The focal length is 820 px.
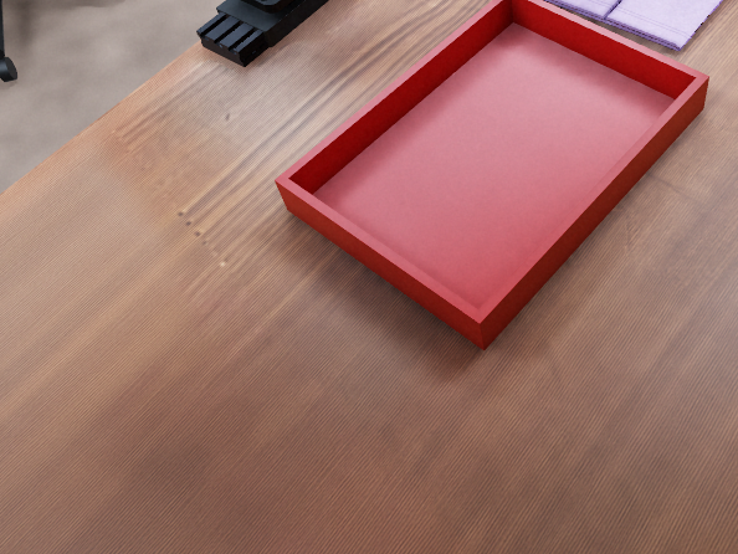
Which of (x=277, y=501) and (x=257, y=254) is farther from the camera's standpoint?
(x=257, y=254)

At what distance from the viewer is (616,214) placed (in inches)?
24.70

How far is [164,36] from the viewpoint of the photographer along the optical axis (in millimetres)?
2066

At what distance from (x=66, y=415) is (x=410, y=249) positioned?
0.272 metres

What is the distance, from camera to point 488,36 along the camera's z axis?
752 millimetres

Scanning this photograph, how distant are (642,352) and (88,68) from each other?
1.800 m

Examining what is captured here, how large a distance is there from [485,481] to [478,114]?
1.072 feet

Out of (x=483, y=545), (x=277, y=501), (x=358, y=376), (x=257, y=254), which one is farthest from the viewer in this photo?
(x=257, y=254)

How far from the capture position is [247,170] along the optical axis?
729 mm

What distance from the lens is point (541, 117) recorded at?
0.693 meters

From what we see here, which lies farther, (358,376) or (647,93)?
(647,93)

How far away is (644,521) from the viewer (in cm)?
49.9

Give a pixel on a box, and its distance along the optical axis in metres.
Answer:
(428, 199), 0.667 metres

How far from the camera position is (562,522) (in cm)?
51.0

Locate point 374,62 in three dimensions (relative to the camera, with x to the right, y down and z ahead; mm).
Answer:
(7, -206, 778)

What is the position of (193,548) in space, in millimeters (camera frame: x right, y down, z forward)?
(-107, 170, 554)

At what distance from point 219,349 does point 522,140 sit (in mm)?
297

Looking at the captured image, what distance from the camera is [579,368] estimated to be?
0.563 meters
